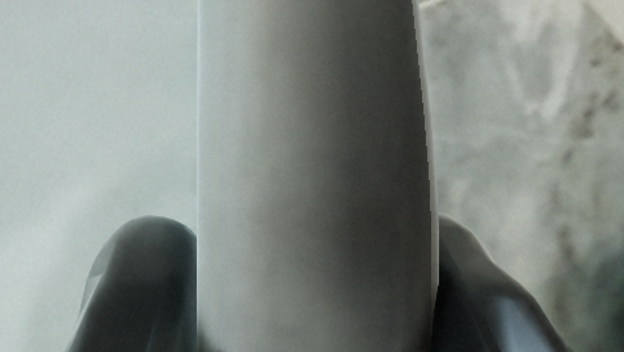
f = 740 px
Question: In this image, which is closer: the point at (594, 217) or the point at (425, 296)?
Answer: the point at (425, 296)

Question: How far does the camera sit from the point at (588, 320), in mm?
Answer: 751 mm

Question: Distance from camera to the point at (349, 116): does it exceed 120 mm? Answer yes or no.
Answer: no

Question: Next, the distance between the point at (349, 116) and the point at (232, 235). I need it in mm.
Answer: 16 mm

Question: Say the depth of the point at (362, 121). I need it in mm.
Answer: 70 mm

